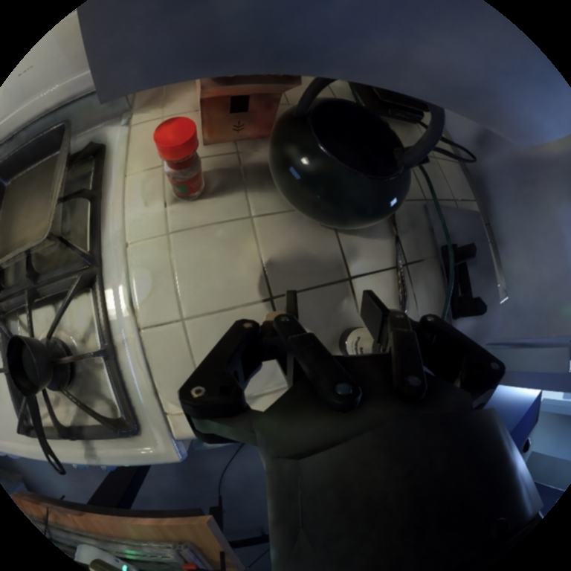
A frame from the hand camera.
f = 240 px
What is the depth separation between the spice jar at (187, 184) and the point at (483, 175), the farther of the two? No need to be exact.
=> 0.17 meters.
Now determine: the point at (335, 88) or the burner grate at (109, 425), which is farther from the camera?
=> The point at (335, 88).
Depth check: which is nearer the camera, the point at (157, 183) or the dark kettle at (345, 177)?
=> The dark kettle at (345, 177).
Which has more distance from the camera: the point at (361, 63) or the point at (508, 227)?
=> The point at (508, 227).
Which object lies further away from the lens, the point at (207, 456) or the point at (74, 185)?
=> The point at (207, 456).
